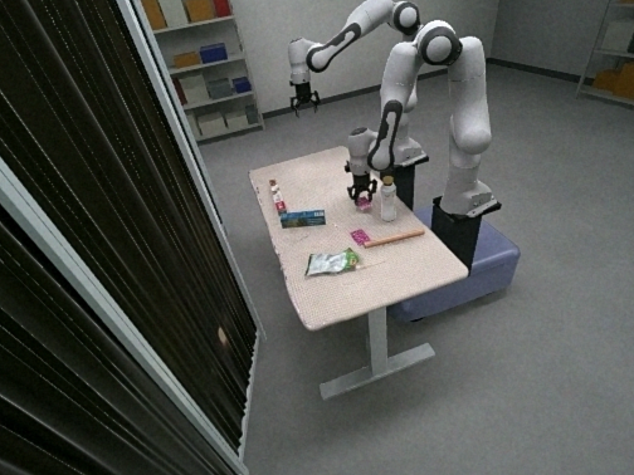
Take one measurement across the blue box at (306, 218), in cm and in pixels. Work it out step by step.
Physical size ≈ 19.7 cm
Edge pixels: (280, 221), (325, 217)
Apparent size = √((325 − 280)² + (221 − 217)²) = 45 px
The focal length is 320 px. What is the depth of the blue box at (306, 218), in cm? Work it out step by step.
Distance from the camera = focal length × physical size ÷ apparent size = 320 × 19.7 ÷ 45 = 140.1 cm
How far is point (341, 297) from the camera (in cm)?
108.6
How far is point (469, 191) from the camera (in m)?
1.253
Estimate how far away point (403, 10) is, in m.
1.278
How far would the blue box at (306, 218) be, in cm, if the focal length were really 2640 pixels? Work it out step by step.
Distance from the camera = focal length × physical size ÷ apparent size = 2640 × 19.7 ÷ 45 = 1155.7 cm
